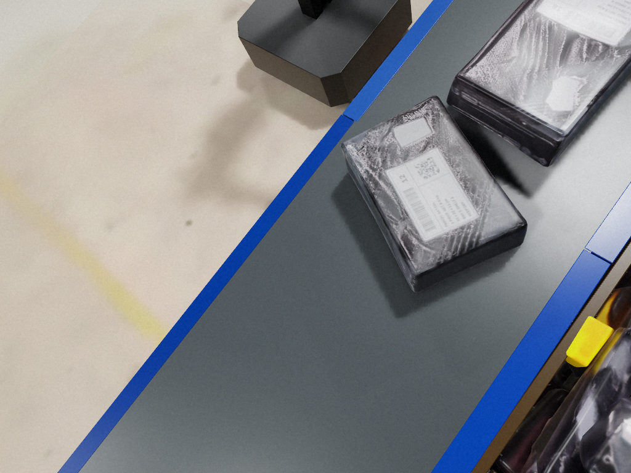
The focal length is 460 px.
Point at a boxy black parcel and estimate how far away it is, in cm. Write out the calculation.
Position in the image: (455, 233)
Endpoints: (394, 115), (474, 265)
Size in pixels = √((474 - 394)² + (265 - 115)²) = 170 px
True size ≈ 30.8 cm
Distance = focal length × true size / size in pixels = 460 × 30.8 / 170 = 83.3 cm
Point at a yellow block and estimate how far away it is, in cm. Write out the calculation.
Position in the image: (598, 338)
Endpoints: (574, 366), (601, 322)
Size in pixels = √((601 - 574)² + (366 - 322)²) = 52 px
True size ≈ 9.0 cm
Distance = focal length × true size / size in pixels = 460 × 9.0 / 52 = 79.6 cm
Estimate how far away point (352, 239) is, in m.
0.921
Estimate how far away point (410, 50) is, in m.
1.028
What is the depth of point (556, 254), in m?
0.817
